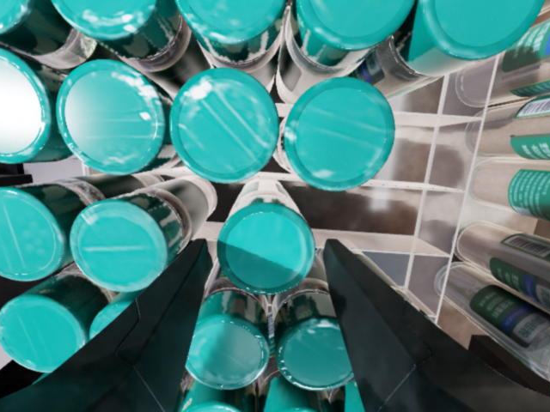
Query: How far away does the green topped spice jar at 9,127 sit from the point where this was shot in m?
Result: 0.081 metres
Query: please estimate depth for the spot at 450,15
I need it in m.
Result: 0.084 metres
Query: hey which is further back, the spot at 11,284 or the spot at 146,131
Result: the spot at 11,284
Query: What's the spatial distance between the spot at 522,143 and the spot at 11,284 in m?
Result: 0.512 metres
